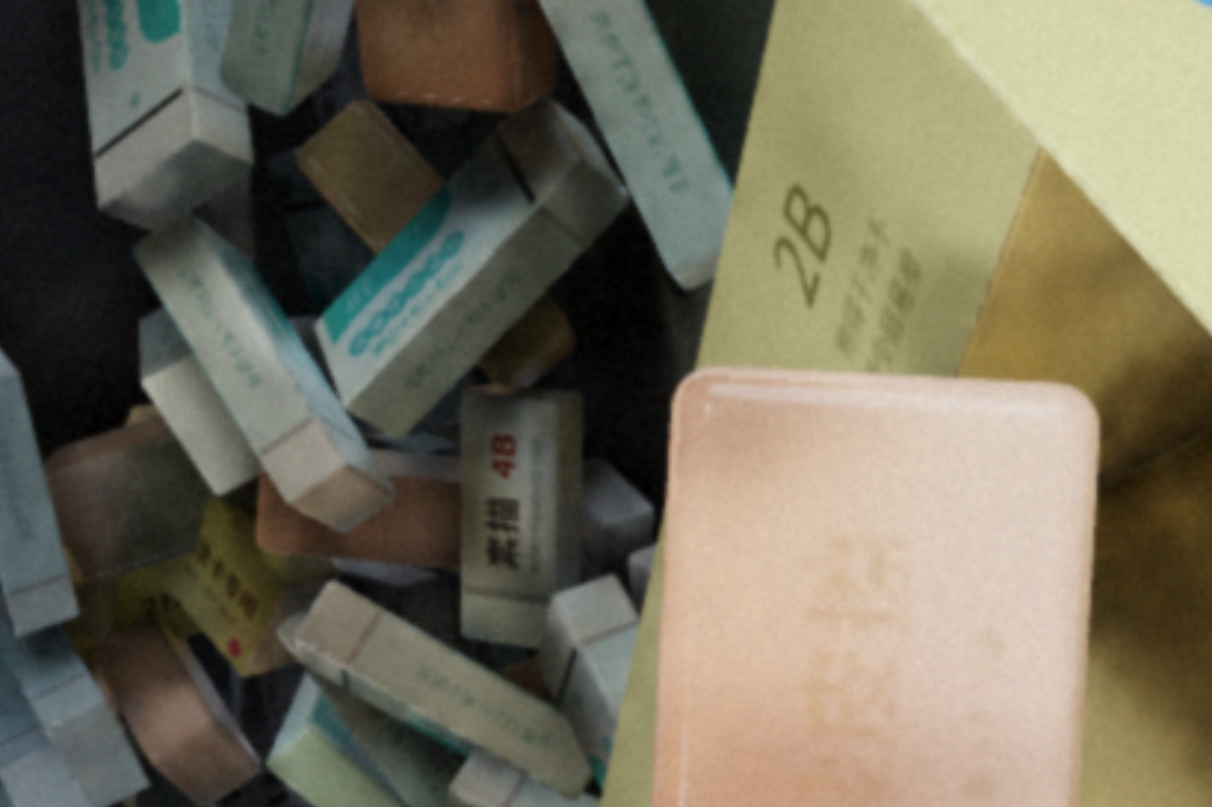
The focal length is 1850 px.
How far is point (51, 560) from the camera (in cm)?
34.4
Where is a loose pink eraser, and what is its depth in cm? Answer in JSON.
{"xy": [903, 784], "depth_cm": 10.6}
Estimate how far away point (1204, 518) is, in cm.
18.7
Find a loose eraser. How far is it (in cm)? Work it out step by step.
Location: (539, 175)
Edges: (340, 396), (591, 137)
Apparent size = sqrt((591 - 340)^2 + (396 - 137)^2) = 361 px
Real size ≈ 5.5 cm
Depth = focal length * real size / apparent size = 1850 * 5.5 / 361 = 28.2 cm
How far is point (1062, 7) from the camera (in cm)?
14.2
